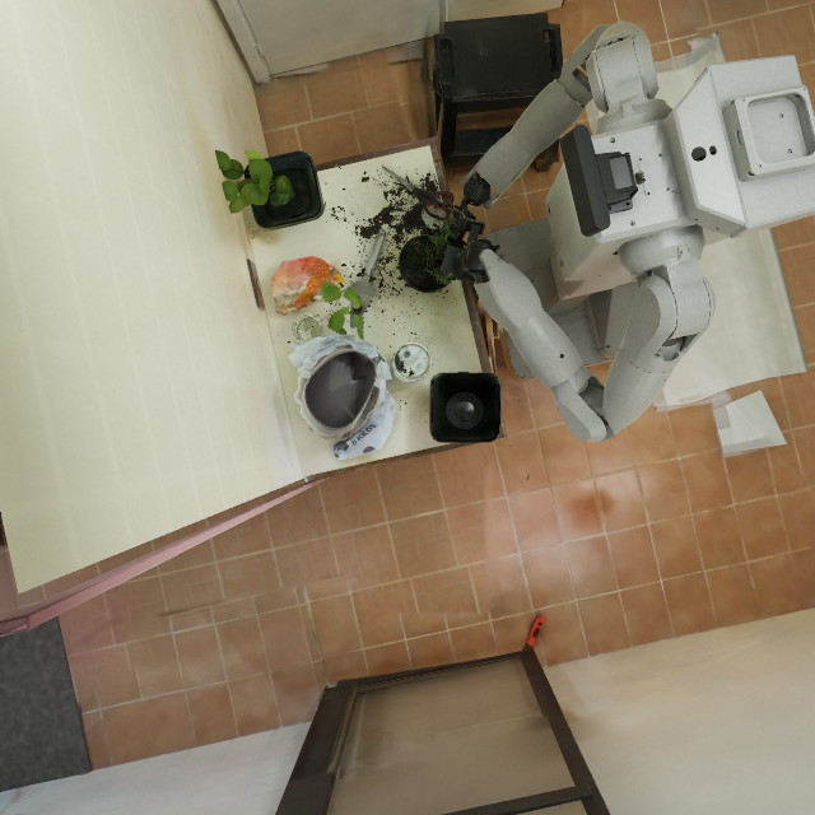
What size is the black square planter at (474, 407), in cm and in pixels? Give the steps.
Real span: about 17.0 cm
Edge pixels: (429, 407), (501, 407)
Span in pixels = 501 - 429 = 72 px
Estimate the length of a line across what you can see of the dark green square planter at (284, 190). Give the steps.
Real span: about 23.4 cm
Edge pixels: (223, 190), (320, 190)
Span in pixels = 320 - 223 = 97 px
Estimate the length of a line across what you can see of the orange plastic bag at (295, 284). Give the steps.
Real span: about 17.7 cm
Edge pixels: (271, 292), (339, 271)
Span in pixels = sqrt((339 - 271)^2 + (292 - 271)^2) = 71 px
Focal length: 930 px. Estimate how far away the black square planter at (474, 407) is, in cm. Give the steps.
Distance = focal length * real span / span in pixels = 930 * 17.0 / 72 = 219.6 cm
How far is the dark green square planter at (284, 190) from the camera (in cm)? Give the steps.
Distance = focal length * real span / span in pixels = 930 * 23.4 / 97 = 224.4 cm
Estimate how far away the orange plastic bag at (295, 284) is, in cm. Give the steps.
Distance = focal length * real span / span in pixels = 930 * 17.7 / 71 = 231.8 cm
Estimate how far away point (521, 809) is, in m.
1.947
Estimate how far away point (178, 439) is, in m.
1.273
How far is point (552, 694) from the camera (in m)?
2.701
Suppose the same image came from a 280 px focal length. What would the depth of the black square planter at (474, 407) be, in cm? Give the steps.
Distance = focal length * real span / span in pixels = 280 * 17.0 / 72 = 66.1 cm
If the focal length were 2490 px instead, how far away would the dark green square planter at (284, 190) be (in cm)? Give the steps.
Distance = focal length * real span / span in pixels = 2490 * 23.4 / 97 = 600.7 cm
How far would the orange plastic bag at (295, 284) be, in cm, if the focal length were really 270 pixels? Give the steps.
Distance = focal length * real span / span in pixels = 270 * 17.7 / 71 = 67.3 cm
